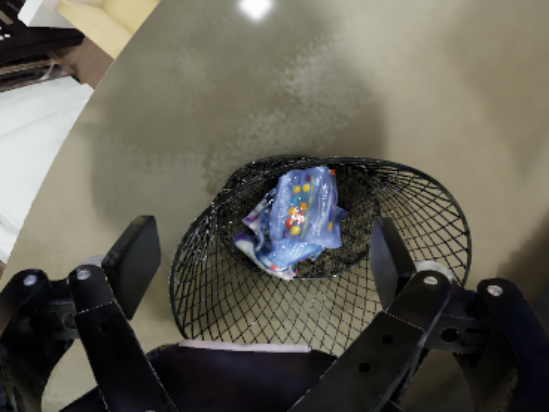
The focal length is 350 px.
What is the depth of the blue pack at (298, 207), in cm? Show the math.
True size ≈ 5.1 cm
Edges: (272, 207), (336, 207)
Size in the image = 336 - 272 = 64 px
Depth = focal length * true size / size in the image = 350 * 5.1 / 64 = 27.9 cm
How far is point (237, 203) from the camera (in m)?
0.294
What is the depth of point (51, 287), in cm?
8.4
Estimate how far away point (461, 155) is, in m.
0.304
